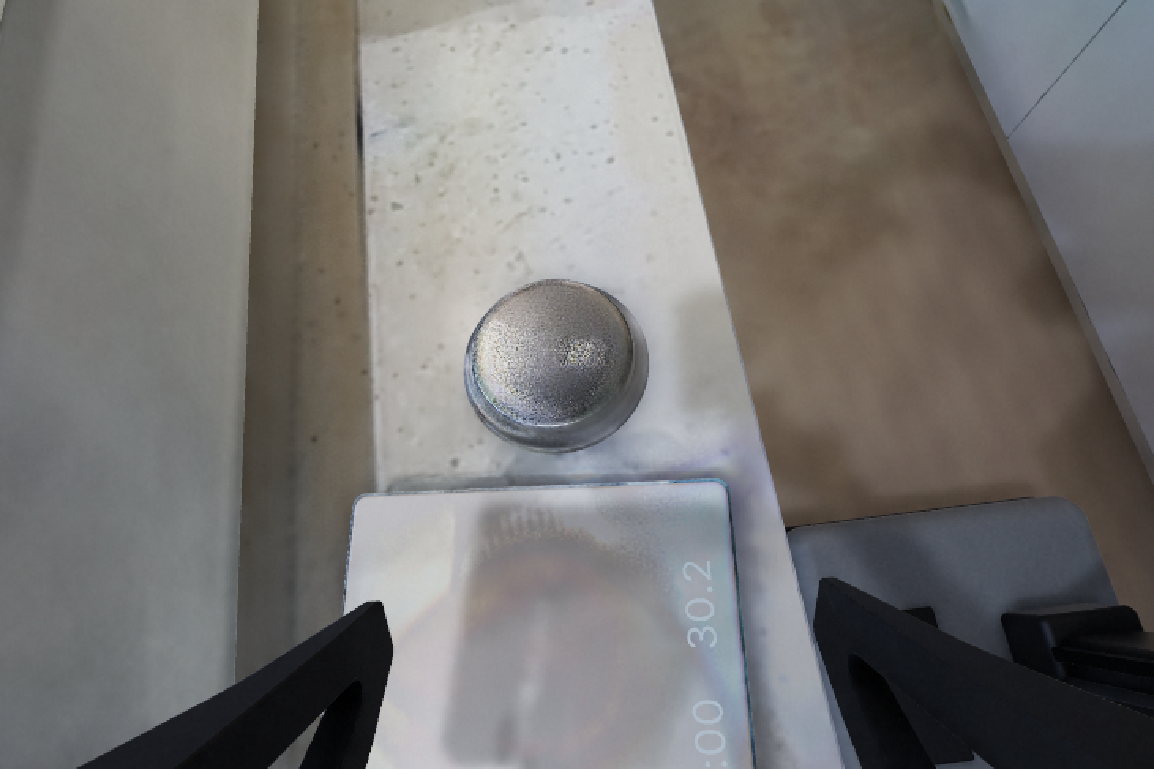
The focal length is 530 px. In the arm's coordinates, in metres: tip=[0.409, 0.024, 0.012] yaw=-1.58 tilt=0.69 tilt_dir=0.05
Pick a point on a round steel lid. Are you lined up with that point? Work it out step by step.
Round steel lid: pixel (554, 359)
Spot straight below the gripper: (611, 603)
Error right in the picture ~ -0.015 m
Error up in the picture ~ 0.084 m
Picture right, in the arm's axes = (cos(yaw), sin(yaw)) = (cos(-1.58), sin(-1.58)) = (-0.009, -1.000)
Picture up, in the arm's axes = (-sin(yaw), cos(yaw)) = (1.000, -0.009)
Move = error right * picture right + error up * picture up = -0.015 * (-0.009, -1.000) + 0.084 * (1.000, -0.009) = (0.084, 0.014) m
Goal = tip + move = (0.409, 0.024) + (0.084, 0.014) = (0.493, 0.038) m
Distance to move = sqrt(0.084**2 + 0.014**2) = 0.085 m
Lined up (within 0.02 m)? 0.085 >= 0.02, so no
